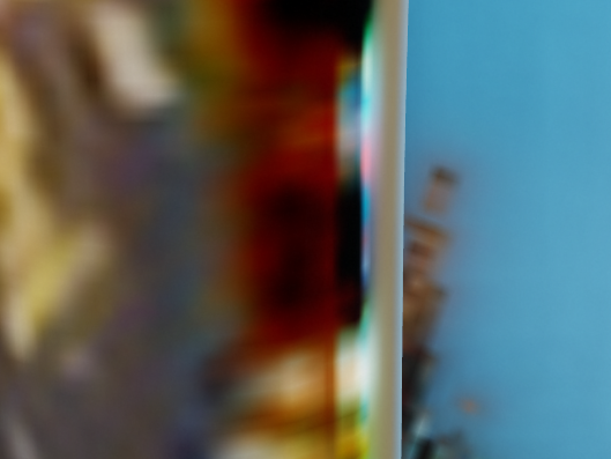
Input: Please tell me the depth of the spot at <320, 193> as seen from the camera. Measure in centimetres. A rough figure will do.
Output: 7 centimetres
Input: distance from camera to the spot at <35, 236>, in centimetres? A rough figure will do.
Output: 7 centimetres
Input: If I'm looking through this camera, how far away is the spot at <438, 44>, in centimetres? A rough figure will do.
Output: 12 centimetres
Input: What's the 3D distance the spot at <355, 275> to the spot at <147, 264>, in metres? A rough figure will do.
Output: 0.01 metres
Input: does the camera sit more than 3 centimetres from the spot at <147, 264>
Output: yep
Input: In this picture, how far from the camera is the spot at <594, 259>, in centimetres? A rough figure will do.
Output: 12 centimetres
